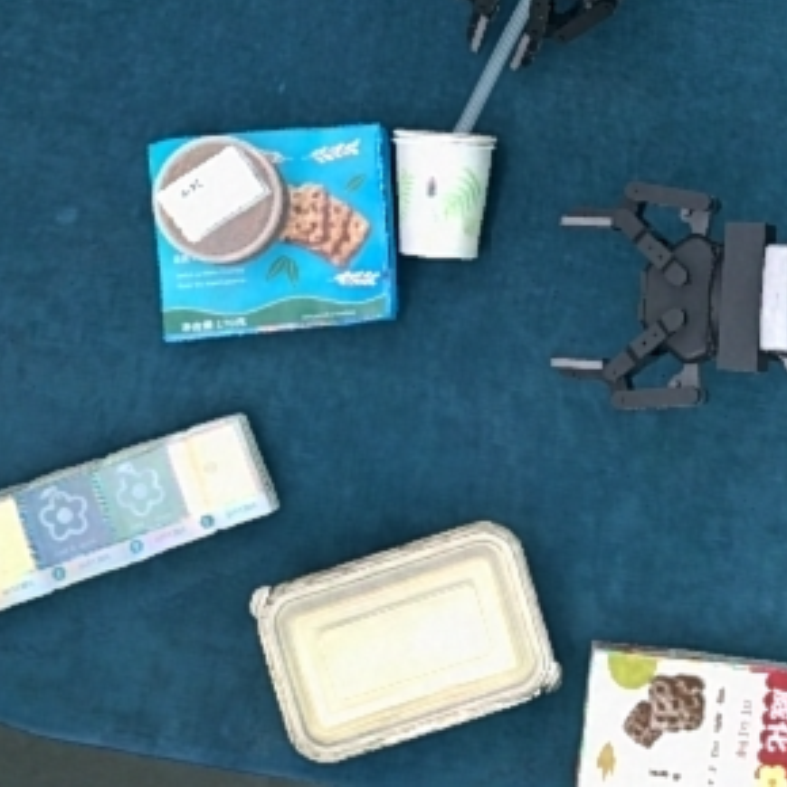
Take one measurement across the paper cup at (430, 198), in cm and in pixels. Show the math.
Actual size ≈ 5.9 cm
Edges: (398, 196), (485, 202)
Size in the image = √((485 − 398)² + (202 − 196)²) = 87 px
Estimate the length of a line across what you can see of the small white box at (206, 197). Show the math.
Actual size ≈ 6.1 cm
Edges: (173, 219), (254, 166)
Size in the image = √((254 − 173)² + (219 − 166)²) = 97 px
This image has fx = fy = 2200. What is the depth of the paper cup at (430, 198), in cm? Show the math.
Depth = focal length × actual size / size in the image = 2200 × 5.9 / 87 = 149.2 cm
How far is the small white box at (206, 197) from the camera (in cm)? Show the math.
Depth = focal length × actual size / size in the image = 2200 × 6.1 / 97 = 138.4 cm
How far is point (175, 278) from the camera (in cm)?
149.5
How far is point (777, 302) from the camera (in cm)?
131.3
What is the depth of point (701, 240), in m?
1.416
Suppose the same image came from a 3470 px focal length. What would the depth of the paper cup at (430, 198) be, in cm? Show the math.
Depth = focal length × actual size / size in the image = 3470 × 5.9 / 87 = 235.3 cm
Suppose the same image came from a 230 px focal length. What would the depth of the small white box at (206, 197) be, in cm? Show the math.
Depth = focal length × actual size / size in the image = 230 × 6.1 / 97 = 14.5 cm
